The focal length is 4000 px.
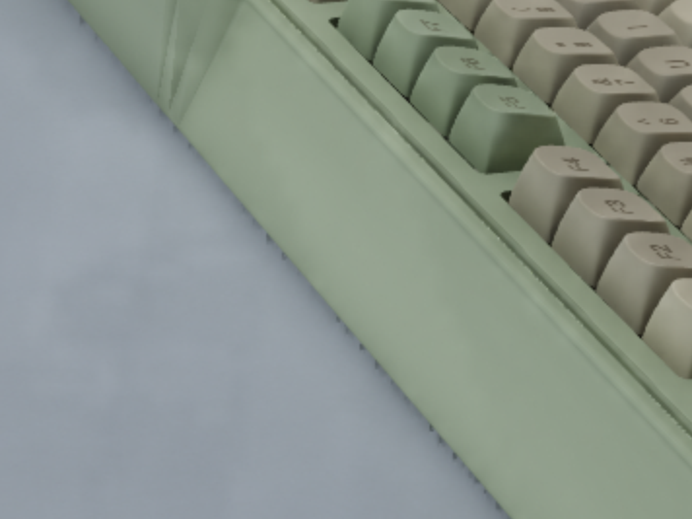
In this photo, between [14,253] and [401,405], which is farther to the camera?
[14,253]

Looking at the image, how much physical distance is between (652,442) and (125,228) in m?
0.164

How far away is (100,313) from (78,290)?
1.1 cm

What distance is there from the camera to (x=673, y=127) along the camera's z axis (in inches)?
30.22

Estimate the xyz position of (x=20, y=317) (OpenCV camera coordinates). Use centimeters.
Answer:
(-6.3, 1.1, 77.2)

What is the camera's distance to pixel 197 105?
84.0 cm

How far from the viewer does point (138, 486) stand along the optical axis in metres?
0.716

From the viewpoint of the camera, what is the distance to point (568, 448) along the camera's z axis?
0.697 metres

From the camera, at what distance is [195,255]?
795 millimetres

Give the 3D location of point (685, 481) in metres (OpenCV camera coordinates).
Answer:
(0.057, 0.037, 0.668)

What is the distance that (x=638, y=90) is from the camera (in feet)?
2.567

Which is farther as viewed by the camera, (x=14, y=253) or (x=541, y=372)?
(x=14, y=253)

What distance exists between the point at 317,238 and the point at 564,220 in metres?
0.070

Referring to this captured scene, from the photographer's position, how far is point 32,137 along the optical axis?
0.842m

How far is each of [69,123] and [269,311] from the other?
0.309 feet

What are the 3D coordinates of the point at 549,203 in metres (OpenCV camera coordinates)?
(0.037, -0.010, 0.738)

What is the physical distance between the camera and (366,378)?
75.2 centimetres

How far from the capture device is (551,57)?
795 millimetres

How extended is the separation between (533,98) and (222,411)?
9.0 cm

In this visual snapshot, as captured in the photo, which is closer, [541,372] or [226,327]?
[541,372]

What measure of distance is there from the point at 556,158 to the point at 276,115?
8.6 centimetres
